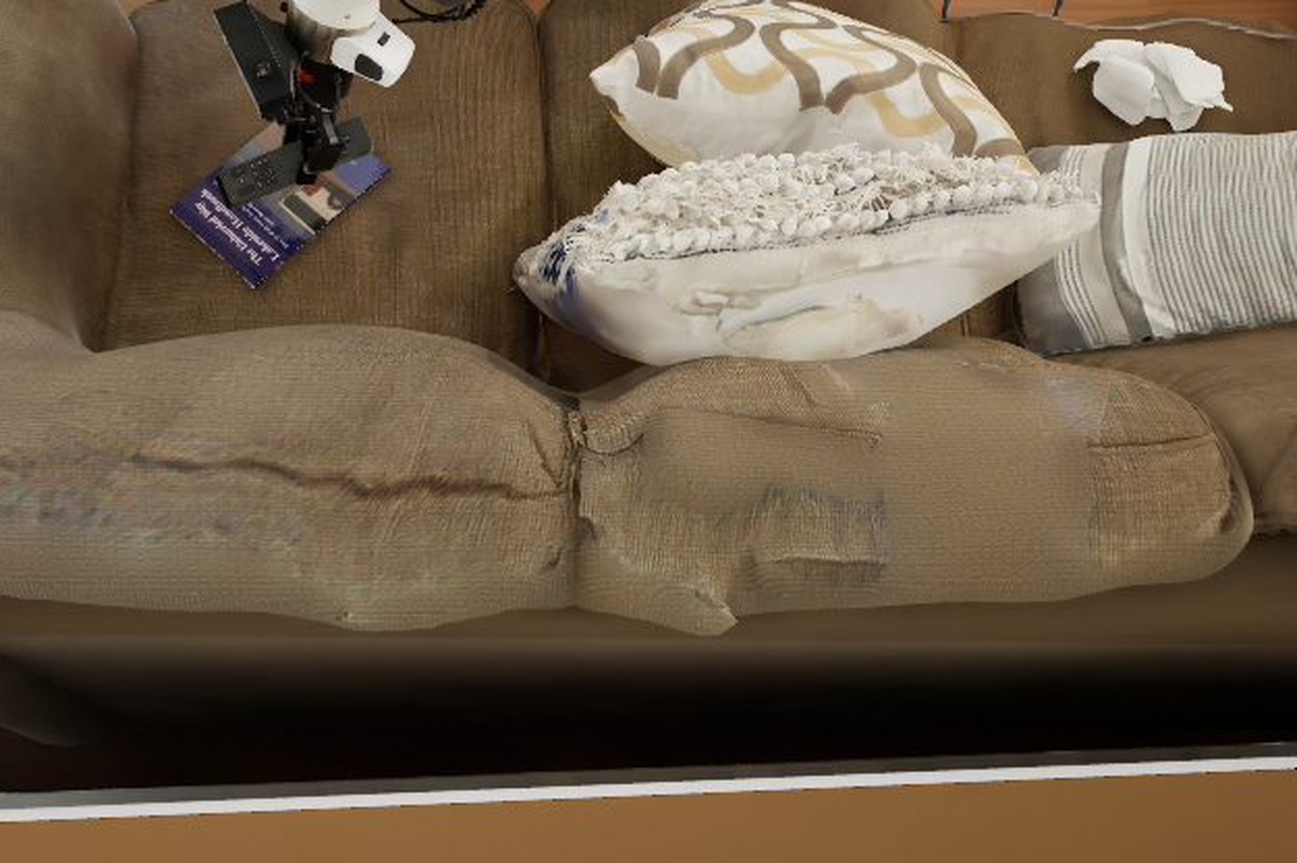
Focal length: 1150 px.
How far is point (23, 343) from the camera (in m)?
1.077
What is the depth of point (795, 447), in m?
0.936
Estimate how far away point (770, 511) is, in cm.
92.0
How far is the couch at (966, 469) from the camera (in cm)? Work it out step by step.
Physical span ≈ 54.0 cm
Edges: (571, 509), (1228, 444)
Apparent span = √((1228 - 571)² + (509 - 444)²) = 660 px
Distance = focal length · physical span / apparent span = 1150 · 54.0 / 660 = 94.1 cm
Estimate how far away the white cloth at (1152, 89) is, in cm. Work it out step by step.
Physical span ≈ 9.0 cm
Edges: (1149, 116), (1158, 43)
Apparent span = √((1158 - 1149)² + (116 - 43)²) = 74 px
Distance = focal length · physical span / apparent span = 1150 · 9.0 / 74 = 139.9 cm
